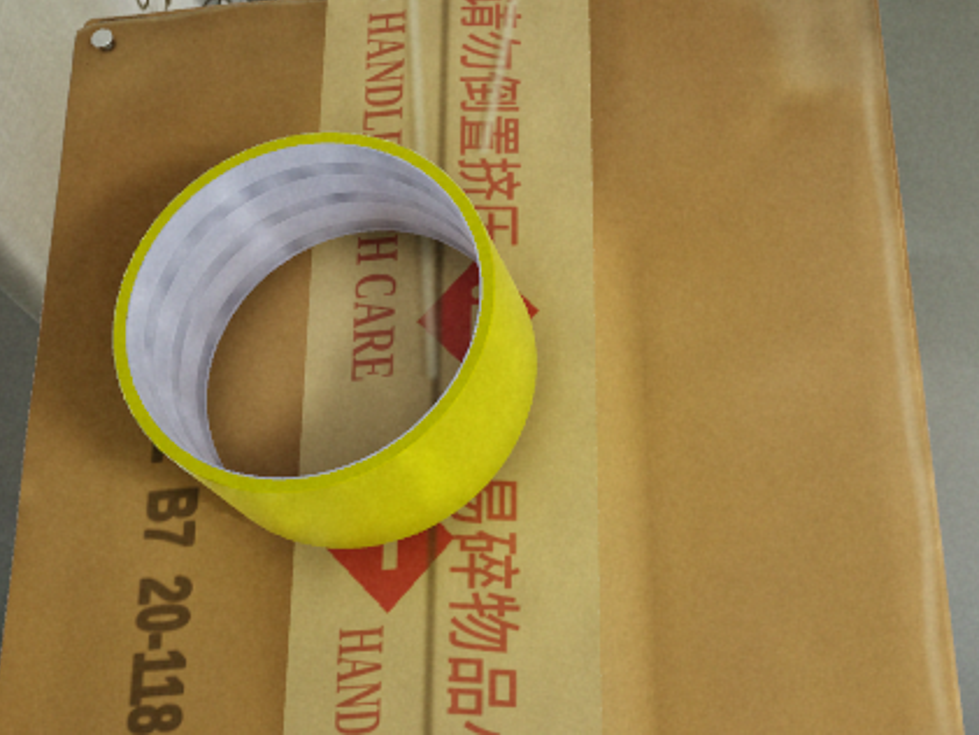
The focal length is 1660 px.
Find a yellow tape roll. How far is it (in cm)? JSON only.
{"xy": [170, 336], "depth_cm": 38.2}
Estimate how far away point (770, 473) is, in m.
0.381
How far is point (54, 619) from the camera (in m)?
0.384
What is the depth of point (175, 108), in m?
0.437
